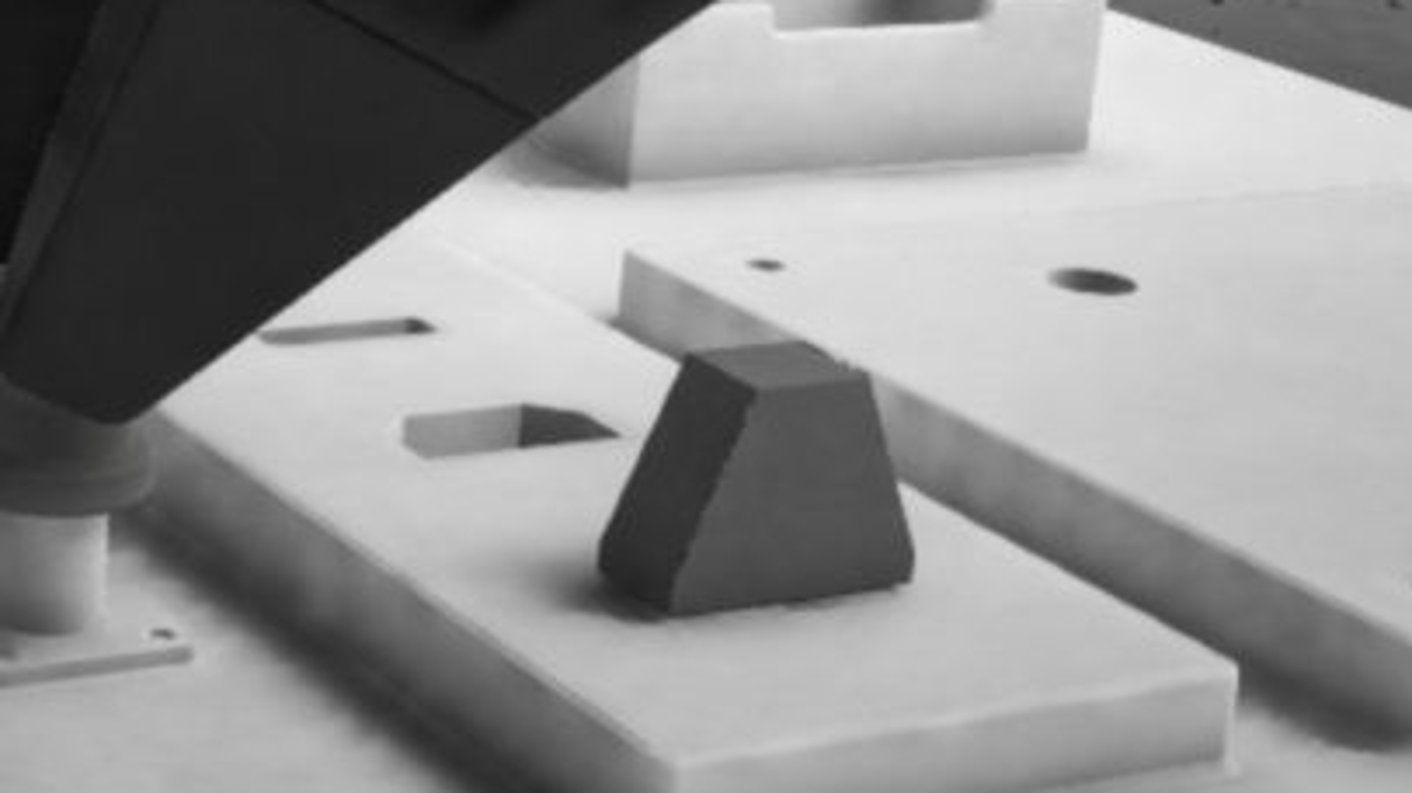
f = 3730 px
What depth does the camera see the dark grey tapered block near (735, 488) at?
263 millimetres

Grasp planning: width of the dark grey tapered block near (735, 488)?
20 millimetres

